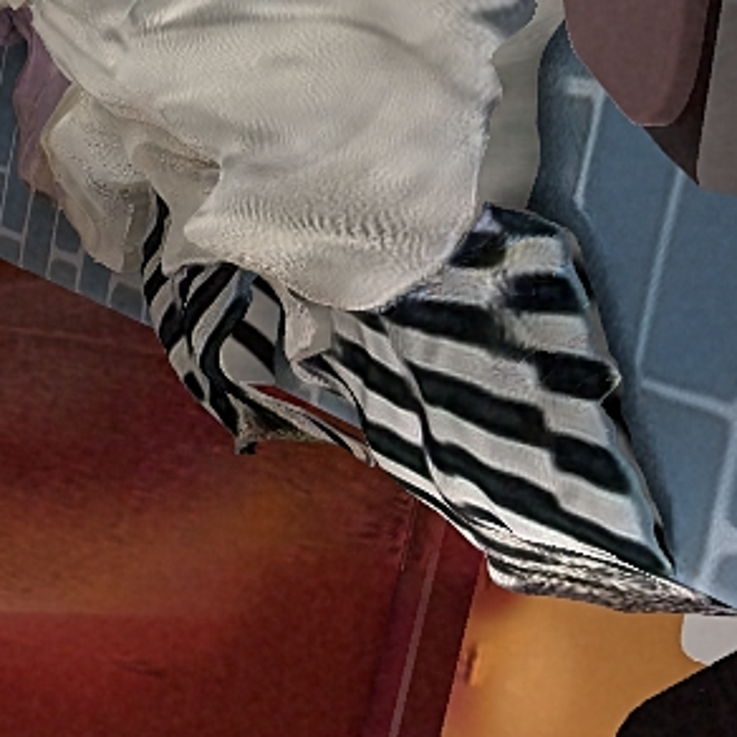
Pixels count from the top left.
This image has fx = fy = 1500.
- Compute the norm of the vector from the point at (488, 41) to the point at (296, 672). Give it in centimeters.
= 124.1
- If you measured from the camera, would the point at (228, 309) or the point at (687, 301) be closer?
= point at (687, 301)
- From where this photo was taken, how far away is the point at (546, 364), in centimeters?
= 44.2
